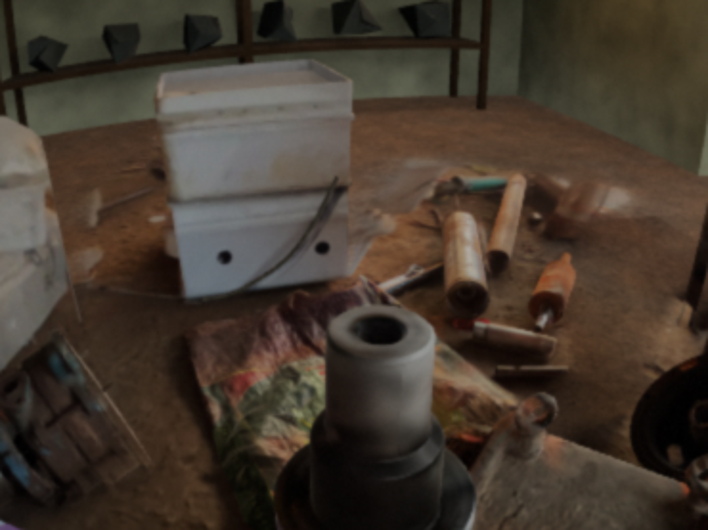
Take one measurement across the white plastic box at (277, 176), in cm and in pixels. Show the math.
Real size ≈ 41.1 cm
Edge pixels: (166, 188), (349, 169)
Size in the image = sqrt((349 - 166)^2 + (188 - 169)^2) = 184 px
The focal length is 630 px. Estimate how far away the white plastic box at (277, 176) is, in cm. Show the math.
Depth = focal length * real size / size in the image = 630 * 41.1 / 184 = 140.7 cm
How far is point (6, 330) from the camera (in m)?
1.11
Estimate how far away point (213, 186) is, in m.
1.32
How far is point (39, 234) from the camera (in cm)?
114.8
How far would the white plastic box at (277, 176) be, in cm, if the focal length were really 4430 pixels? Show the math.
Depth = focal length * real size / size in the image = 4430 * 41.1 / 184 = 989.5 cm
